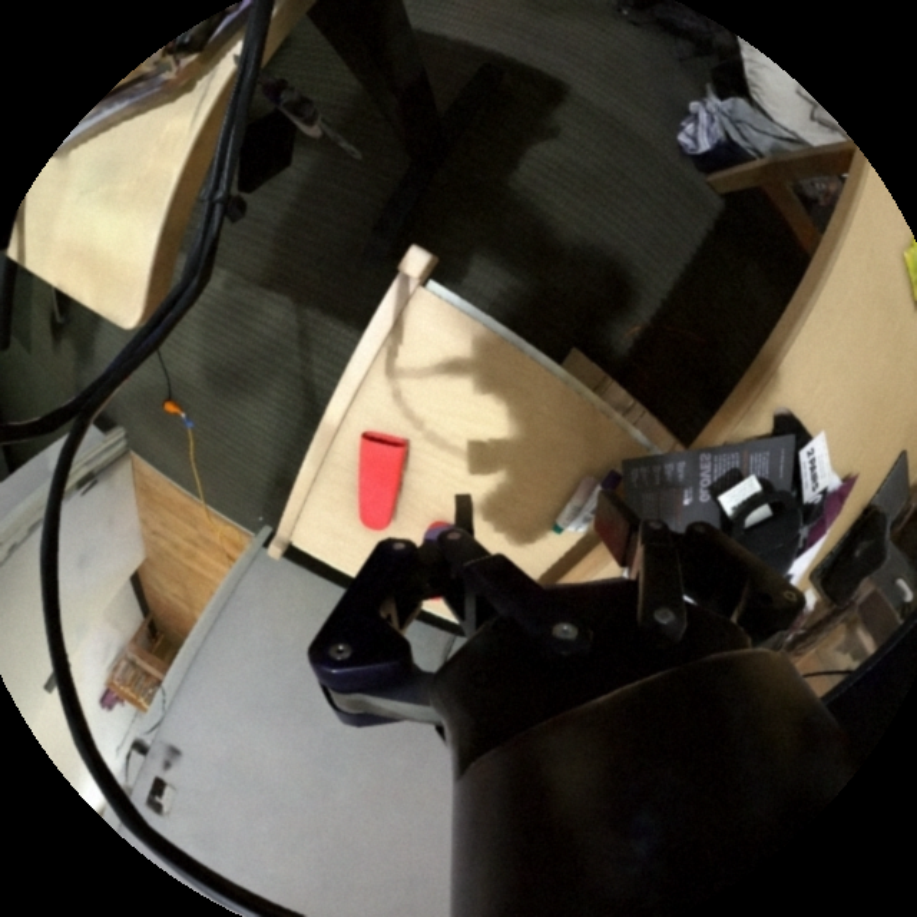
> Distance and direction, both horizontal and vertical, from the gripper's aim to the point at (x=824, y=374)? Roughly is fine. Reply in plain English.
Correction is 28 centimeters right and 9 centimeters up.
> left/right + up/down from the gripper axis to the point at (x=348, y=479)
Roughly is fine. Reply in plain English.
Aligning the claw with the point at (x=348, y=479) in the gripper's frame takes 15 centimeters left and 5 centimeters down.
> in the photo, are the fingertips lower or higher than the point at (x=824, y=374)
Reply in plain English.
The fingertips are lower in the photo.
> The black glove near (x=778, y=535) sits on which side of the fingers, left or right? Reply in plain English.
Right!
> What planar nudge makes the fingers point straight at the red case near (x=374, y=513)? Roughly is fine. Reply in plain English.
12 centimeters left and 8 centimeters down, then it's aligned.
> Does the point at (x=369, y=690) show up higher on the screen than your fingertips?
No.
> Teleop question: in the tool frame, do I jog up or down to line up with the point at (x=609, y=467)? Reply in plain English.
To aim directly at the point at (x=609, y=467), the end effector must shift, in its own frame, down.
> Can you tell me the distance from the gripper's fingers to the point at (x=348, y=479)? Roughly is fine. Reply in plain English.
The gap is 23 centimeters.
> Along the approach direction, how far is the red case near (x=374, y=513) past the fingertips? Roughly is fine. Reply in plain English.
Close to 15 centimeters.
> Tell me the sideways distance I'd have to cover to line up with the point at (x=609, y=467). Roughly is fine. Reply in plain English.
I'd say 11 centimeters right.
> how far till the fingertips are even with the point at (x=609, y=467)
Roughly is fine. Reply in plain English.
15 centimeters more.
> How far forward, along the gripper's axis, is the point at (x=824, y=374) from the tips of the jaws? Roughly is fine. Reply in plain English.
About 4 centimeters along the axis.
